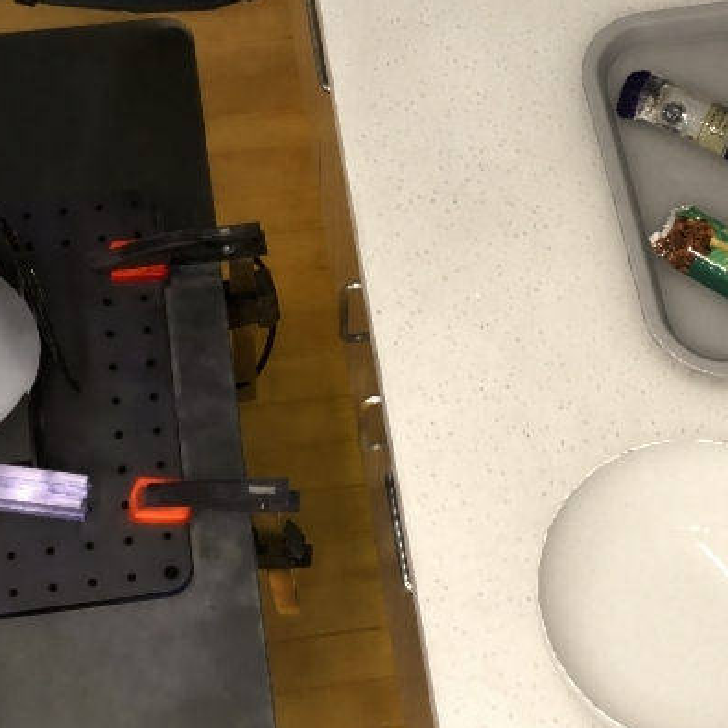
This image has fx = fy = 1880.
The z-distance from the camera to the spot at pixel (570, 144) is 4.5 feet.
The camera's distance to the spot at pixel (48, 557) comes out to 4.0 feet.
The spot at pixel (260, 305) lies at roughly 4.5 feet from the camera.
